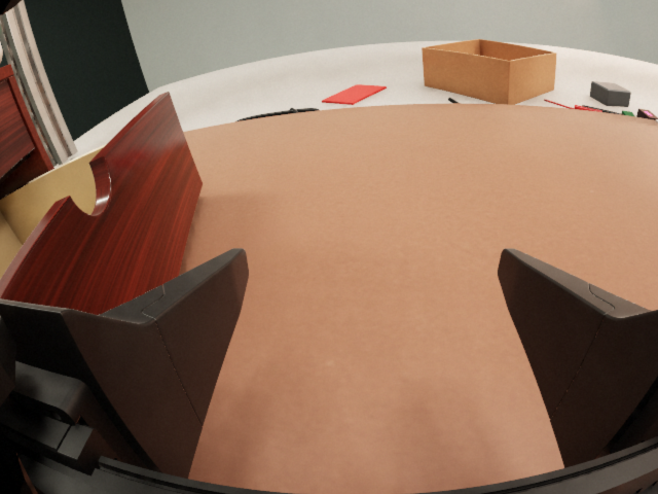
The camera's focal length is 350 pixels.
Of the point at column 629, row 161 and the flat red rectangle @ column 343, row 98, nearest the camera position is the point at column 629, row 161.
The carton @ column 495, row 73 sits 0.416 m from the camera.
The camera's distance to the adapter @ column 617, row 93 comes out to 0.396 m.
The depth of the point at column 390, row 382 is 0.154 m.
